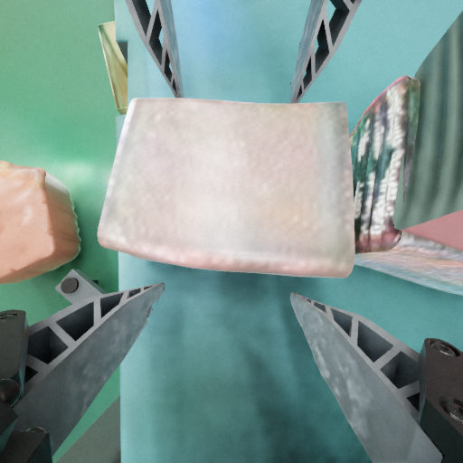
(1) Quick one: is pixel 302,359 leftward of the tool tip? (Y/N)
Solution: N
(2) I need to center on pixel 203,301. Shift left or right?
Solution: Left
(3) What horizontal-and-vertical displacement aligns the gripper with pixel 224,365?
Solution: Left by 0.1 in, down by 2.8 in
(4) What is the depth value of pixel 302,359?
Solution: 6.1 in
(5) How much more forward travel do the fingers need to be level with pixel 224,365?
Solution: 0.9 in
(6) Where does pixel 203,301 lie vertically with respect to the gripper's line of approach, according to the wrist camera?
Solution: Down by 1.2 in
